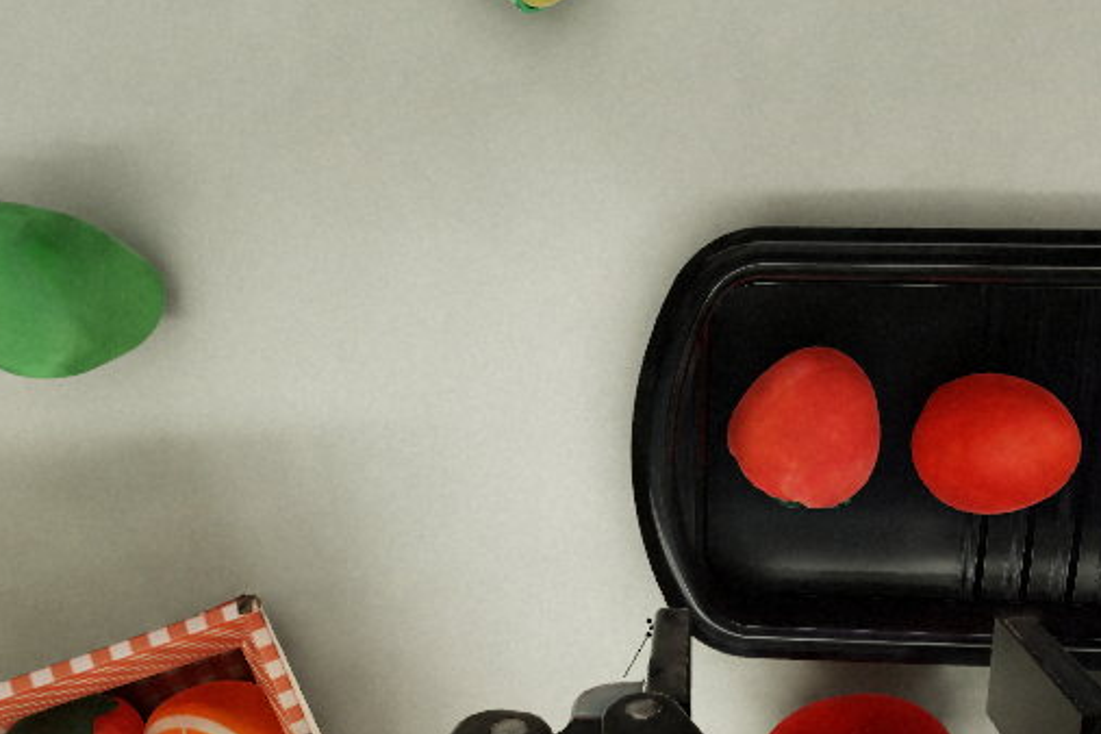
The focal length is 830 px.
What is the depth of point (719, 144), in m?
0.301
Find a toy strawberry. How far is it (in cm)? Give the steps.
Location: (804, 450)
Edges: (767, 495), (855, 362)
Size in the image = sqrt((855 - 767)^2 + (495 - 362)^2) = 159 px
Actual size: about 5.2 cm
Depth = focal length * actual size / size in the image = 830 * 5.2 / 159 = 27.1 cm
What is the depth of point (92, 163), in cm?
31.7
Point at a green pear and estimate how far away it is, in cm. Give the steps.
Location: (59, 263)
Edges: (65, 213), (65, 377)
Size in the image = 377 - 213 = 164 px
Actual size: about 5.4 cm
Depth = focal length * actual size / size in the image = 830 * 5.4 / 164 = 27.3 cm
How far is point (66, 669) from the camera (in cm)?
24.0
